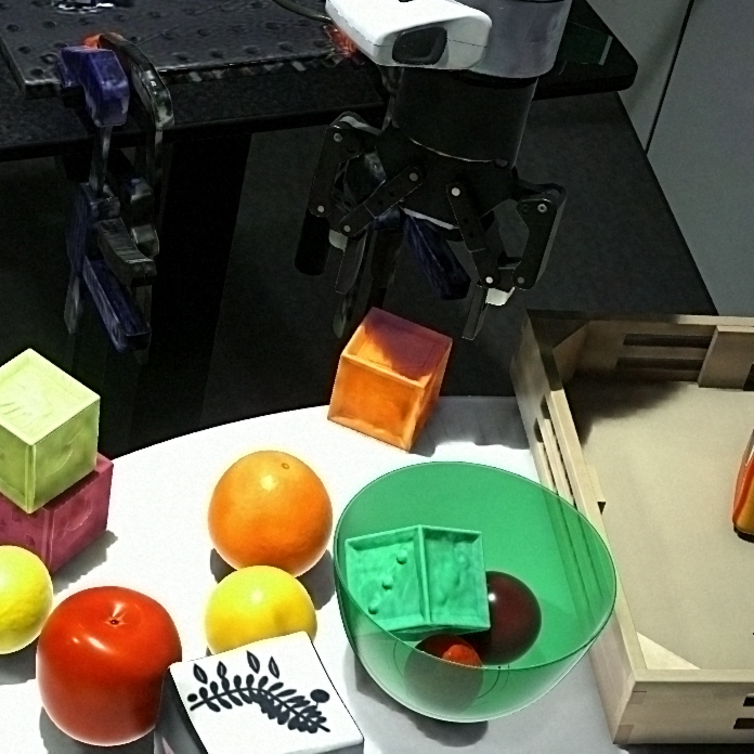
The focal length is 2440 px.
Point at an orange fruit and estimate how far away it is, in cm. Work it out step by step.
Pixel: (277, 504)
Edge pixels: (209, 503), (333, 520)
Size in the image = √((333 - 209)² + (520 - 503)²) = 125 px
Physical size ≈ 6.9 cm
Depth = focal length · physical size / size in the image = 2440 · 6.9 / 125 = 134.7 cm
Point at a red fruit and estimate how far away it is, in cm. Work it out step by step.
Pixel: (113, 698)
Edge pixels: (73, 737), (134, 590)
Size in the image = √((134 - 73)² + (737 - 590)²) = 159 px
Physical size ≈ 8.0 cm
Depth = focal length · physical size / size in the image = 2440 · 8.0 / 159 = 122.8 cm
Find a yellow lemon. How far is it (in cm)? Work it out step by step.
Pixel: (14, 593)
Edge pixels: (1, 546), (1, 654)
Size in the image = 654 - 546 = 108 px
Physical size ≈ 5.7 cm
Depth = focal length · physical size / size in the image = 2440 · 5.7 / 108 = 128.8 cm
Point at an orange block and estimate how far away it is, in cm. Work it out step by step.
Pixel: (382, 347)
Edge pixels: (366, 434), (411, 321)
Size in the image = √((411 - 366)² + (434 - 321)²) = 122 px
Physical size ≈ 7.4 cm
Depth = focal length · physical size / size in the image = 2440 · 7.4 / 122 = 148.0 cm
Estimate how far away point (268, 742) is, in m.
1.176
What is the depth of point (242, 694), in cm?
119.7
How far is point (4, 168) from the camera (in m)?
2.835
